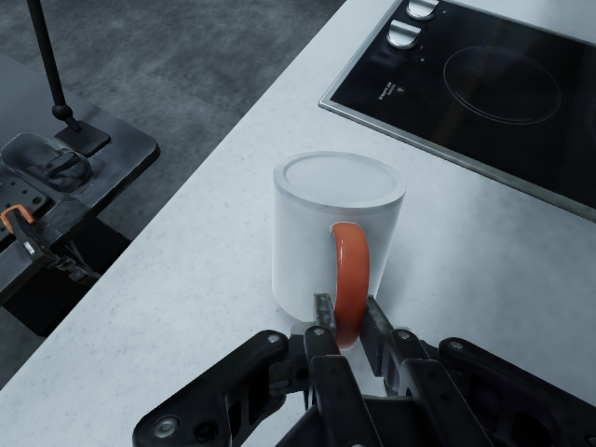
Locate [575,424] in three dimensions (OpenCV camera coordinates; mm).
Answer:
(73, 53, 79)

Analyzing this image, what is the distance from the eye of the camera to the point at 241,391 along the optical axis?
93 mm

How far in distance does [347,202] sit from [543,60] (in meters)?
0.441

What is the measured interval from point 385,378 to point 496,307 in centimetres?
19.2

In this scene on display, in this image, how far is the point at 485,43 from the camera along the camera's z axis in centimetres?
41.5

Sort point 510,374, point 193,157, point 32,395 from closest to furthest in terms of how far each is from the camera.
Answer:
point 510,374
point 32,395
point 193,157

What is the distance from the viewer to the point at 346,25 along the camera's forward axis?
437mm

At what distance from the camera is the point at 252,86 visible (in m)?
1.632

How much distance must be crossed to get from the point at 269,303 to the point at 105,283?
0.145 metres

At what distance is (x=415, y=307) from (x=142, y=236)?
25.7cm

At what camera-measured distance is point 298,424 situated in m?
0.079

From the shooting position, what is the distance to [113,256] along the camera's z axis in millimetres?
991

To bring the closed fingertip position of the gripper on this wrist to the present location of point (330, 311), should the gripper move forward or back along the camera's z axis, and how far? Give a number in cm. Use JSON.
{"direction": "back", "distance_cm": 2.3}

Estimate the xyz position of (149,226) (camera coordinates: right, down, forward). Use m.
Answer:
(-0.143, 0.003, 0.287)

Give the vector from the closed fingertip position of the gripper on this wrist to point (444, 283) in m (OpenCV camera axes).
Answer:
(0.107, 0.005, 0.103)

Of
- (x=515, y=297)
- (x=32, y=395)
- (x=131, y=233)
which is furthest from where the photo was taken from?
(x=131, y=233)

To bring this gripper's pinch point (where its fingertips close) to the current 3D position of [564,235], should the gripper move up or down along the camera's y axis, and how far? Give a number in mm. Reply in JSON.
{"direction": "up", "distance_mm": 38}

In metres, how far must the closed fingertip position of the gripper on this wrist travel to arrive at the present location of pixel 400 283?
0.122

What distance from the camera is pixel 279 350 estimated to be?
0.354 feet

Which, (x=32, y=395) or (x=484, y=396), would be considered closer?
(x=484, y=396)

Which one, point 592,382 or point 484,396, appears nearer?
point 484,396

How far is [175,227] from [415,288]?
23.0cm

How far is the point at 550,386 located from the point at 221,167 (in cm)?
30.0

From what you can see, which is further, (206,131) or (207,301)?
(206,131)

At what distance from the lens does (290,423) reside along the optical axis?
21.9 centimetres

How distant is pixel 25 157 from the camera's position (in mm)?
402

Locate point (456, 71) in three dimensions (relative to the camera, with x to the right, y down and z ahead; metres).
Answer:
(0.206, -0.197, 0.388)
